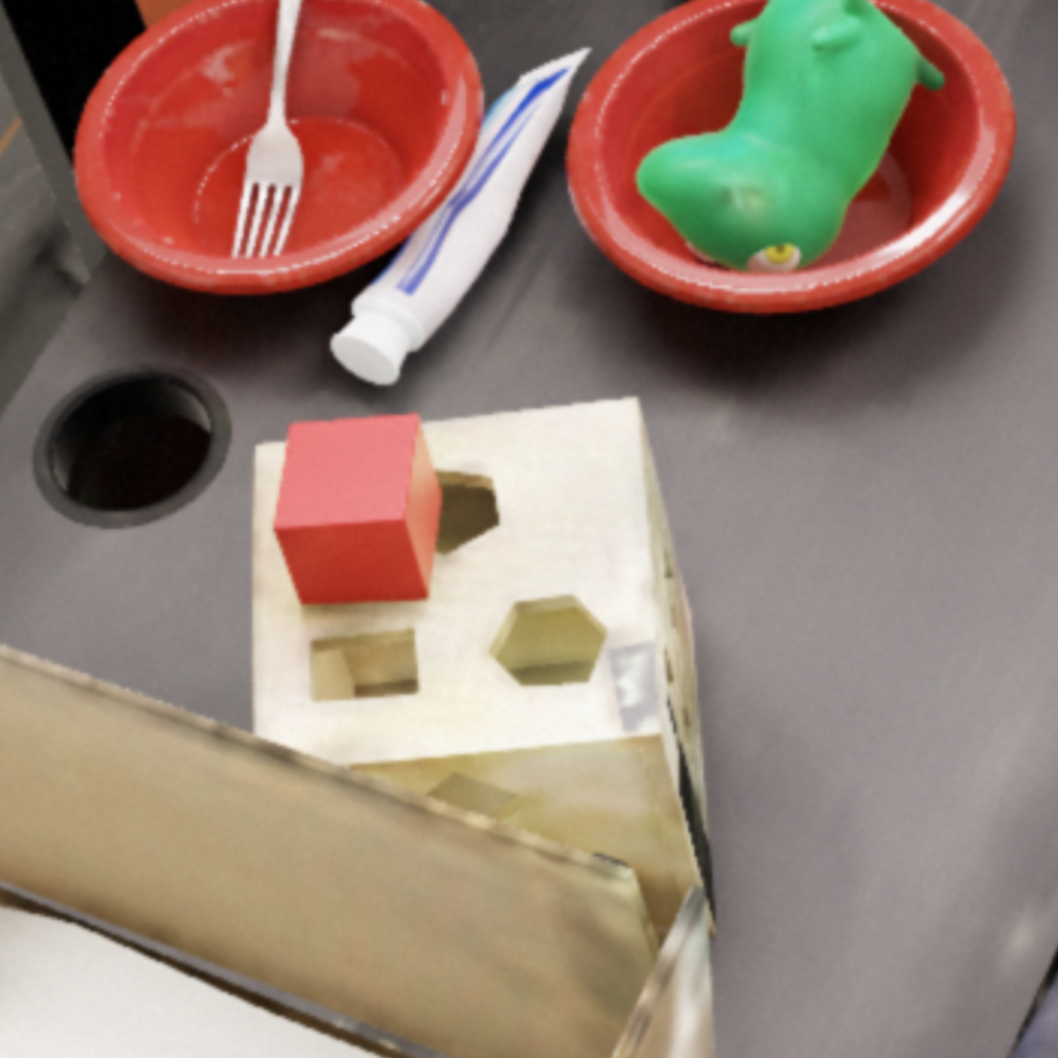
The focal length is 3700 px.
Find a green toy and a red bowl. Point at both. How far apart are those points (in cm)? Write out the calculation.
Green toy: pixel (798, 124), depth ≈ 147.5 cm
Red bowl: pixel (139, 187), depth ≈ 160.2 cm
Gap in the image plane ≈ 25.7 cm
Depth gap = 160.2 − 147.5 = 12.7 cm
Total distance = √(gap in the image plane² + depth gap²) = √(25.7² + 12.7²) = 28.7 cm
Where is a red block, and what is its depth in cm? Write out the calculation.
Position in the image: (362, 500)
Opposite edges: (357, 417), (357, 603)
Apparent size = 603 − 417 = 186 px
Actual size ≈ 6.6 cm
Distance = focal length × actual size ÷ apparent size = 3700 × 6.6 ÷ 186 = 131.3 cm
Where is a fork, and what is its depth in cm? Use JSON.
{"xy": [281, 166], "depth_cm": 161.3}
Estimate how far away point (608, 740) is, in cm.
124.5
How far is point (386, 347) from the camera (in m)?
1.517
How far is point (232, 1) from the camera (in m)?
1.622
